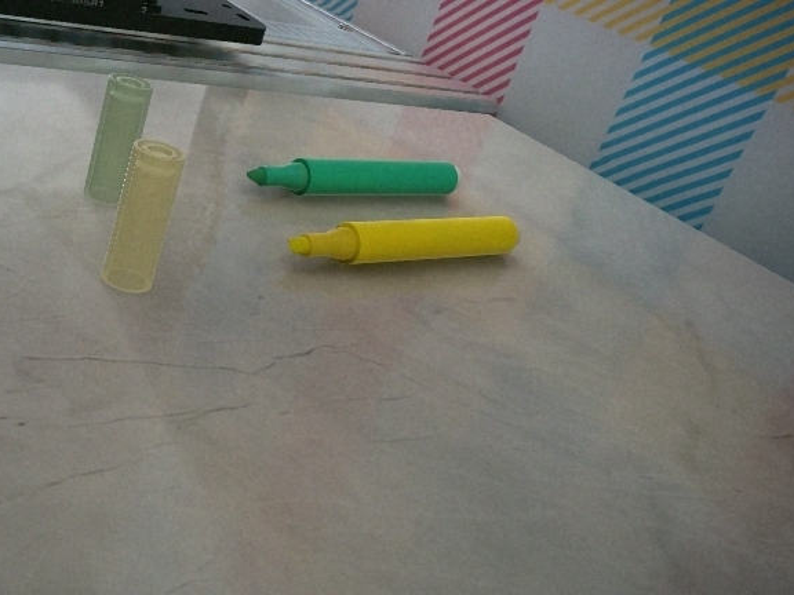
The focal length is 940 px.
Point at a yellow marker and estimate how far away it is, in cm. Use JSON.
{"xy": [490, 240], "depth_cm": 37.4}
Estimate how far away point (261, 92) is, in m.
0.506
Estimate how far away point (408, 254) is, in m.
0.346
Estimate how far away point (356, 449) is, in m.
0.234
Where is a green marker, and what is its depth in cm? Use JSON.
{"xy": [415, 172], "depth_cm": 41.5}
